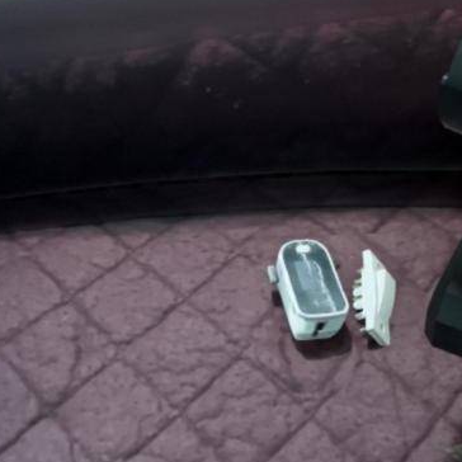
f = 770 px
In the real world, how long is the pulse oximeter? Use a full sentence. In the real world, the longest dimension of the pulse oximeter is about 2.4 inches.
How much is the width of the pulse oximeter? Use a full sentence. To fit around the pulse oximeter, the fingers should spread 1.4 inches.
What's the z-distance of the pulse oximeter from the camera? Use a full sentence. The camera sees the pulse oximeter at a depth of 17.3 inches.
